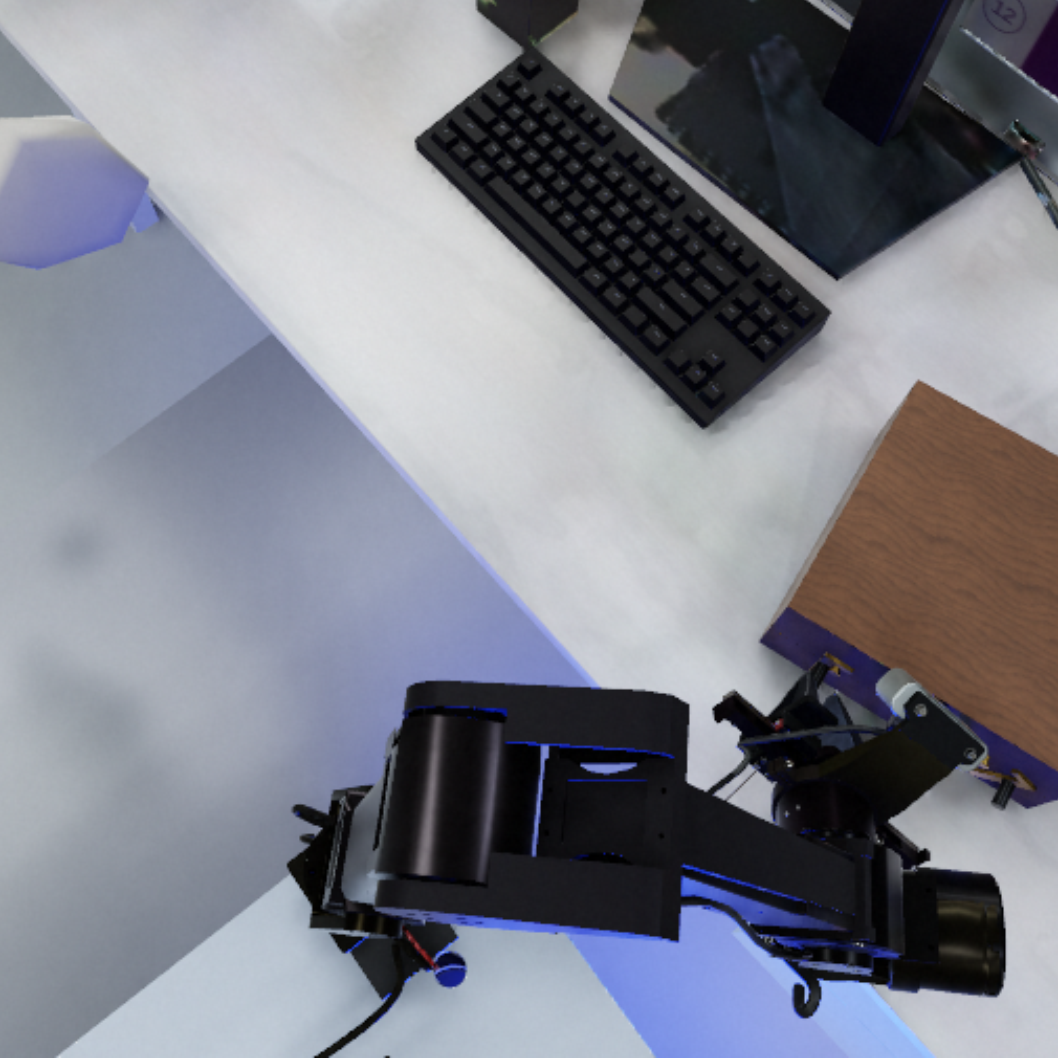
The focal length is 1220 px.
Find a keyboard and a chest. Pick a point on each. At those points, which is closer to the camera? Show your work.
Keyboard: pixel (640, 267), depth ≈ 100.0 cm
Chest: pixel (989, 591), depth ≈ 81.2 cm
Compare the depths: 81.2 < 100.0
Closer to the camera: chest
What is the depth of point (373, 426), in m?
0.97
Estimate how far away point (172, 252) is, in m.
1.92
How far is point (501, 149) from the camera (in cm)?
105.1
